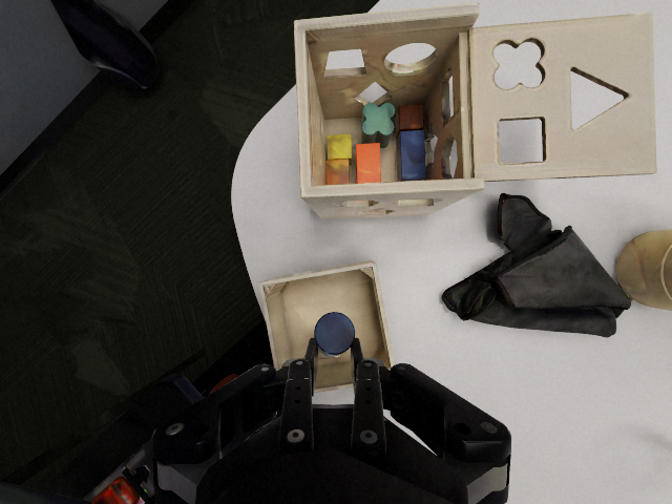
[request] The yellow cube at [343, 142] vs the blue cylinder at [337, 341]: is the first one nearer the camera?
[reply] no
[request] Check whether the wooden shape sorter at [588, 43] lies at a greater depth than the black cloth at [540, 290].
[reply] no
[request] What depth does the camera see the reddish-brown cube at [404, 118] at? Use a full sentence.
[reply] The photo places the reddish-brown cube at [404, 118] at a depth of 11.8 in.
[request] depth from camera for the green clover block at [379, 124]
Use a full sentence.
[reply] The green clover block at [379, 124] has a depth from the camera of 11.4 in.
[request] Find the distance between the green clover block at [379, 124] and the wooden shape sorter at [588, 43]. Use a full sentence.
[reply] As the crow flies, the green clover block at [379, 124] to the wooden shape sorter at [588, 43] is 6.8 in.
